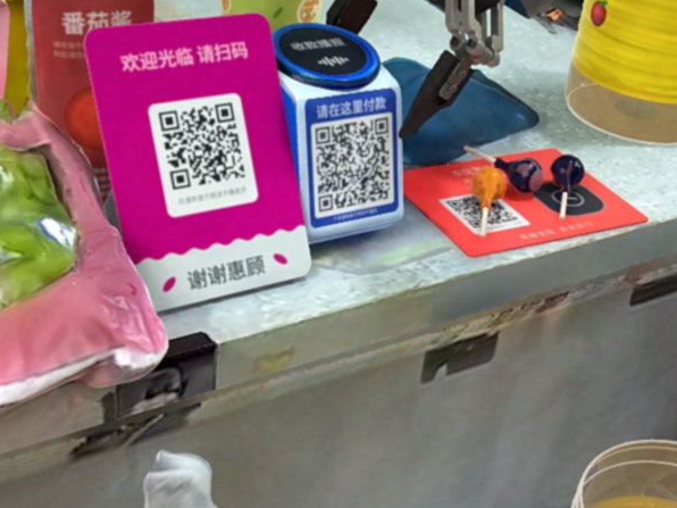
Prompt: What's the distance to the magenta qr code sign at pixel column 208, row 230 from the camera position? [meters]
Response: That's 0.658 meters.

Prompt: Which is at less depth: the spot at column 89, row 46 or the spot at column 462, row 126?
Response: Closer: the spot at column 89, row 46

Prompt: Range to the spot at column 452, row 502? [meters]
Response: The camera is 0.869 meters from the spot at column 452, row 502.

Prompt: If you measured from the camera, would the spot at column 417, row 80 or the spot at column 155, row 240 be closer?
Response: Closer: the spot at column 155, row 240

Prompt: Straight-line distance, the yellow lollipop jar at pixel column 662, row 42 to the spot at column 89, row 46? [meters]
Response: 0.466 meters or so.

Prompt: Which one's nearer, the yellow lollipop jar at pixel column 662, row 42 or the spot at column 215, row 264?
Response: The spot at column 215, row 264 is in front.

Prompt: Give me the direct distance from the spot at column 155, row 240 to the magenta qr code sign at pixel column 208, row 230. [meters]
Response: It's about 0.033 meters.

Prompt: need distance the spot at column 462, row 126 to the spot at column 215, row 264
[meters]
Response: The distance is about 0.292 meters.

